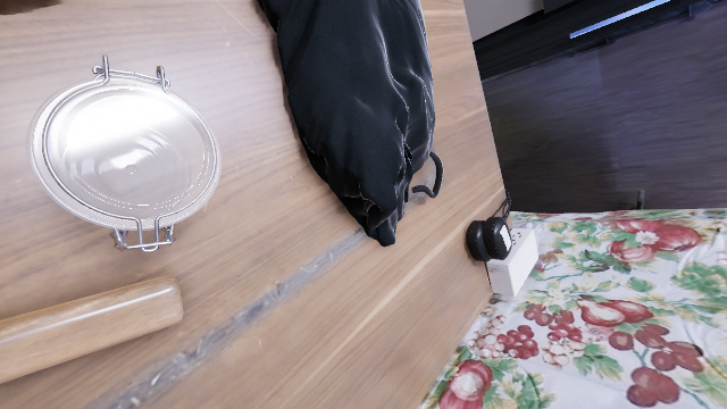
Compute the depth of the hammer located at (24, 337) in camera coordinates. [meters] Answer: 0.159 metres
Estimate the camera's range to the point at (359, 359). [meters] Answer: 0.348 metres
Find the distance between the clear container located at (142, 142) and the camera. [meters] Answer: 0.146 metres
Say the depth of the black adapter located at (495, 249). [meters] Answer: 0.485 metres
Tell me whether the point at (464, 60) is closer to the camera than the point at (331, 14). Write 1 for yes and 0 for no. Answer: 0
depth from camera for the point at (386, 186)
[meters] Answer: 0.300 metres
